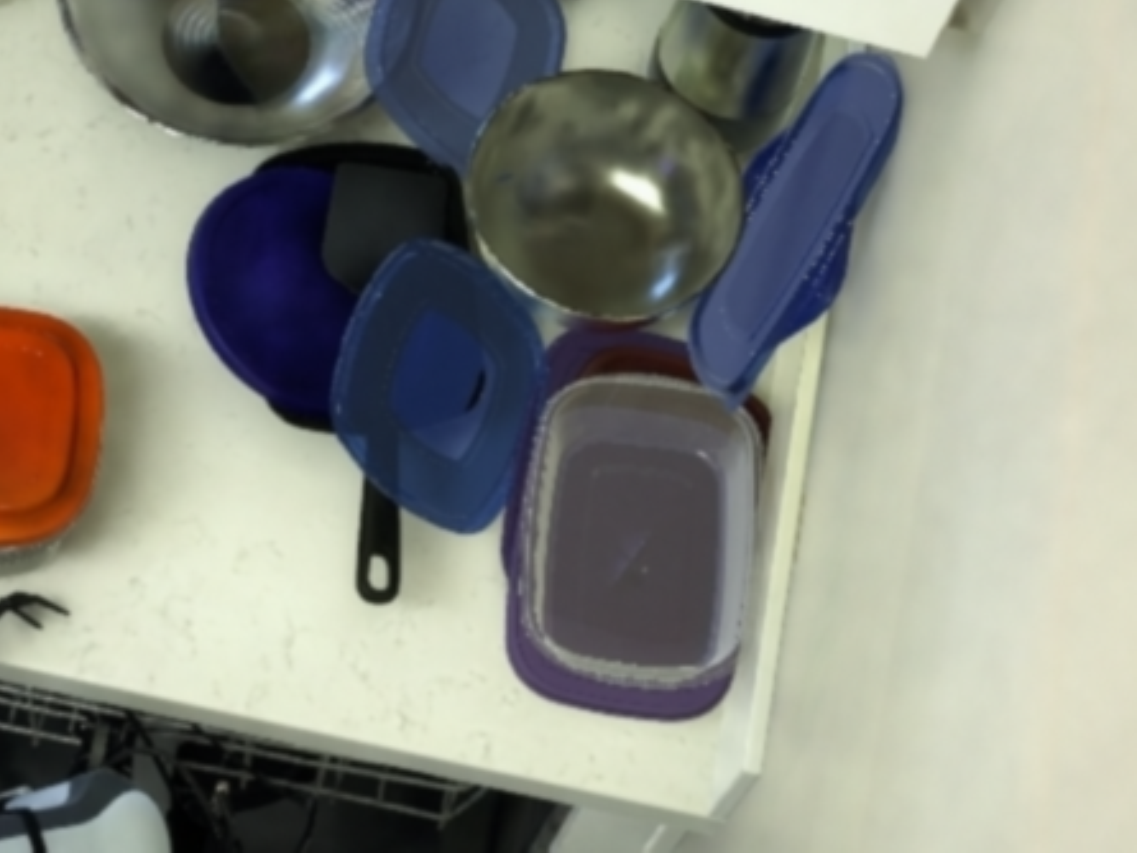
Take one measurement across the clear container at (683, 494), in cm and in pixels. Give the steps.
Real size: about 15.9 cm
Edge pixels: (523, 523), (763, 539)
Size in pixels = sqrt((763 - 523)^2 + (539 - 523)^2) = 241 px
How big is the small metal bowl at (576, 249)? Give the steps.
Real size: about 19.2 cm
Edge pixels: (478, 240), (733, 155)
Size in pixels = sqrt((733 - 478)^2 + (240 - 155)^2) = 269 px
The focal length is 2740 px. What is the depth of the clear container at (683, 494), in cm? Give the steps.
Depth = focal length * real size / size in pixels = 2740 * 15.9 / 241 = 180.8 cm
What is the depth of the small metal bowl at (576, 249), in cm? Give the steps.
Depth = focal length * real size / size in pixels = 2740 * 19.2 / 269 = 195.6 cm
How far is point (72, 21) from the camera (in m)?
1.91
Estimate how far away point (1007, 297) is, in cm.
134.8
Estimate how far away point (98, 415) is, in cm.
177.4
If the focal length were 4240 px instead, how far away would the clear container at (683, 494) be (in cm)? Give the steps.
Depth = focal length * real size / size in pixels = 4240 * 15.9 / 241 = 279.7 cm
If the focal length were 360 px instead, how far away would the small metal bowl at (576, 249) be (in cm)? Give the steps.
Depth = focal length * real size / size in pixels = 360 * 19.2 / 269 = 25.7 cm
